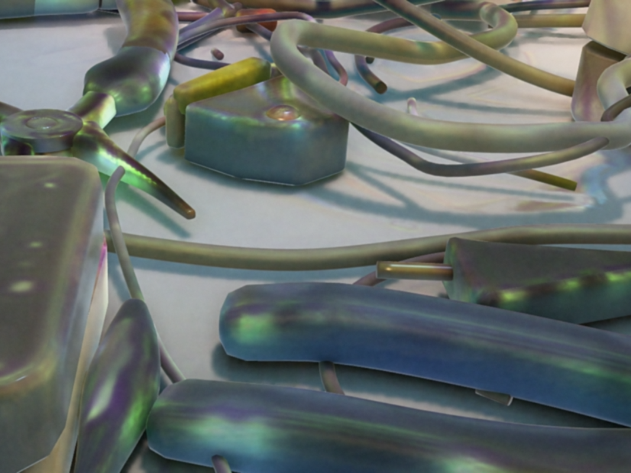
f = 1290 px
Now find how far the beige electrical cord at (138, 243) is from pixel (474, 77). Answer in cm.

A straight line from pixel (474, 77) to the beige electrical cord at (138, 243) would be 16.4cm long.

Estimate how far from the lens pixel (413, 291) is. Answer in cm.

In this image, the depth of pixel (413, 291) is roughly 27.8cm.

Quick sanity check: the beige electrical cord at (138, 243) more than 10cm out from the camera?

Yes.

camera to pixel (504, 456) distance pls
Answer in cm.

The camera is separated from pixel (504, 456) by 20.1cm.

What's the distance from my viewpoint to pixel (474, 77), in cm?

From the lens, pixel (474, 77) is about 40.6cm away.

